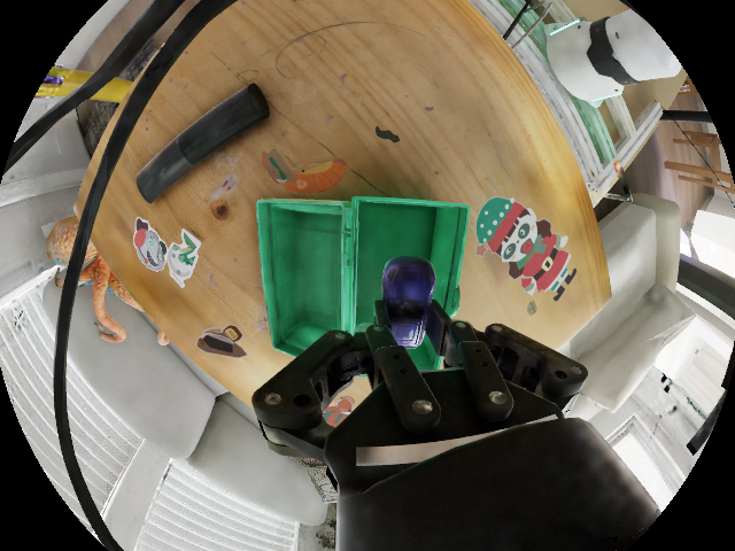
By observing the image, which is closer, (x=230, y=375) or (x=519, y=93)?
(x=519, y=93)

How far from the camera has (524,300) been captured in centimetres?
25.4

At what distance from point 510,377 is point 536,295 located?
18.5 centimetres

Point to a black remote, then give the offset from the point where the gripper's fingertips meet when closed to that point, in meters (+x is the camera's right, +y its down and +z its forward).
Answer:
(211, 132), offset (-0.153, -0.143, -0.004)

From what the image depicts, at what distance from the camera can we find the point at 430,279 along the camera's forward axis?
148 mm

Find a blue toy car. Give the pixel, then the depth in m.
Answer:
(410,307), 0.155 m

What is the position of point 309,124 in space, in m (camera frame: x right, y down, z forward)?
(-0.047, -0.123, 0.185)

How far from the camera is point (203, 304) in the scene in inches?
9.50

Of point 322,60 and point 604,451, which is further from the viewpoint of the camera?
point 322,60

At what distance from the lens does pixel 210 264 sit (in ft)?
0.739

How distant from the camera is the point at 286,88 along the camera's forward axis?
0.171m

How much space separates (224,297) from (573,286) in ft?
1.317

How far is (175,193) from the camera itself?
0.644 ft

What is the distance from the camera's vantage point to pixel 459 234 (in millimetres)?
169

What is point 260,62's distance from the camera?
15.9 cm

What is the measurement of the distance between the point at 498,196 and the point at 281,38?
0.244 m

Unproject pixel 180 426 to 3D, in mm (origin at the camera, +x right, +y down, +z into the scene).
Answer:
(-740, 599, 724)

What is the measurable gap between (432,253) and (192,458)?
1.207m
